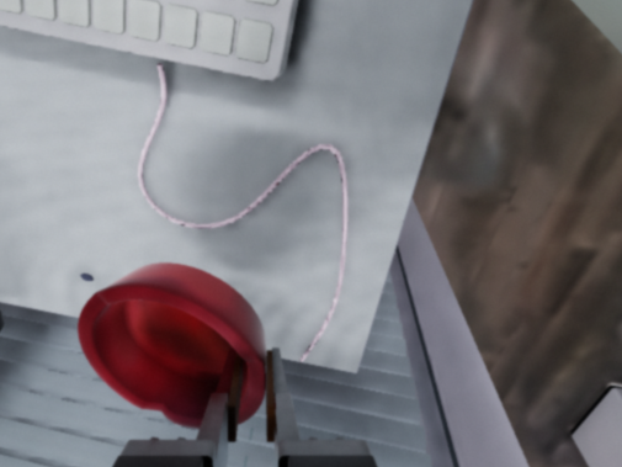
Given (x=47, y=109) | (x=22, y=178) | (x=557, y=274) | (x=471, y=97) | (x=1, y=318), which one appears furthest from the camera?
(x=557, y=274)

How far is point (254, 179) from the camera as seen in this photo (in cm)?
22.5

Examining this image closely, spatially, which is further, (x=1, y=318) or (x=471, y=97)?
(x=471, y=97)

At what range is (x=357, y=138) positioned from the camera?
208 mm

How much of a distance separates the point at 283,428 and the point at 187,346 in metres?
0.104

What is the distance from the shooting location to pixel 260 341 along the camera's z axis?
176mm

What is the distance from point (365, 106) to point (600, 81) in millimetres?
948

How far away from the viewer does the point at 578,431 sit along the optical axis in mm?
1465

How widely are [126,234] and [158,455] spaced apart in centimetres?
19.3

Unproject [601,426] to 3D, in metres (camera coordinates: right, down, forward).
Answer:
(0.935, 0.626, 1.374)

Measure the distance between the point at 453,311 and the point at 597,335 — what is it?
1135mm

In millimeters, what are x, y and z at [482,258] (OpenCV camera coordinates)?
(487, 64, 1134)

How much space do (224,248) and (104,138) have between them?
11.0 centimetres

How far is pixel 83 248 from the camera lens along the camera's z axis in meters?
0.262

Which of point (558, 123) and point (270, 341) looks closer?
point (270, 341)

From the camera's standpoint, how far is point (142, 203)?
23.8cm

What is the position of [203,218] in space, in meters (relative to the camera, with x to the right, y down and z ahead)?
(-0.077, -0.011, 0.242)

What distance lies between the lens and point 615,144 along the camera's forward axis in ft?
3.102

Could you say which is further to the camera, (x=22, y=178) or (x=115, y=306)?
(x=22, y=178)

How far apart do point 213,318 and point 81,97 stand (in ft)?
0.541

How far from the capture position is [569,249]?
110.4cm

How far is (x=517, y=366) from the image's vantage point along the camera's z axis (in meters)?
1.354

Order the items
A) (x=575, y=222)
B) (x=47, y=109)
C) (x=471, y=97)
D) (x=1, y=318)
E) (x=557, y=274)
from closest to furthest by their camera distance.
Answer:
1. (x=47, y=109)
2. (x=1, y=318)
3. (x=471, y=97)
4. (x=575, y=222)
5. (x=557, y=274)
